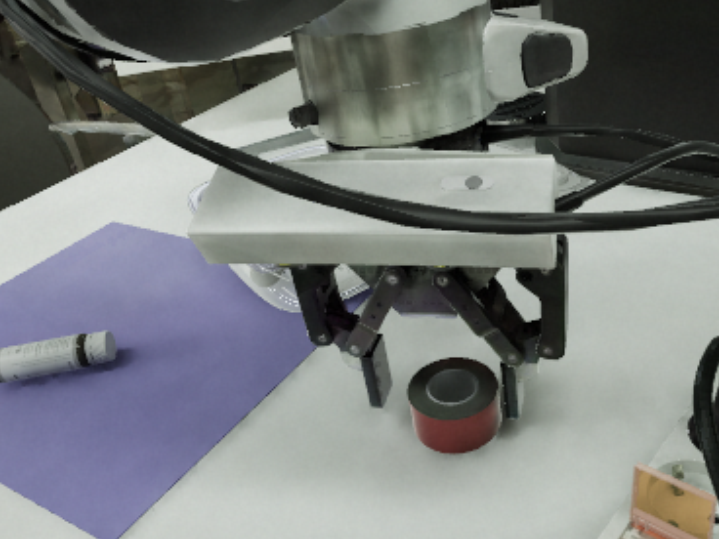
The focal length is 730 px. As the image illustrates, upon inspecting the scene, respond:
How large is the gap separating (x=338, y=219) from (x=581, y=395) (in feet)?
0.776

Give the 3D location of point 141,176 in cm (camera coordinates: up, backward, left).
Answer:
(10.7, -84.9, 24.6)

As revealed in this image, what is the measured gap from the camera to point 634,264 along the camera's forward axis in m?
0.531

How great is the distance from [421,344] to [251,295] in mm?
156

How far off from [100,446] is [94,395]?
0.176 feet

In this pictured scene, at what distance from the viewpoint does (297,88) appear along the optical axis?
3.447 ft

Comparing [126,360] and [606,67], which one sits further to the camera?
[606,67]

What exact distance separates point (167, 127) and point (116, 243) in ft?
1.778

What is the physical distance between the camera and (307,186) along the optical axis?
0.185 m

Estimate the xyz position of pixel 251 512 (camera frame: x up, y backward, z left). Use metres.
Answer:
(-0.127, -0.403, 0.056)

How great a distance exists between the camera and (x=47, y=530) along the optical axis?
42.0 centimetres

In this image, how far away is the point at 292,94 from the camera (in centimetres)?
103.1

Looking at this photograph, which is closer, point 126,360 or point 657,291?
point 657,291

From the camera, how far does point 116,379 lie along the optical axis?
52.2cm

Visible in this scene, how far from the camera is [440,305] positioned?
372 mm

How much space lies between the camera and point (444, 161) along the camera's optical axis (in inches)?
10.28
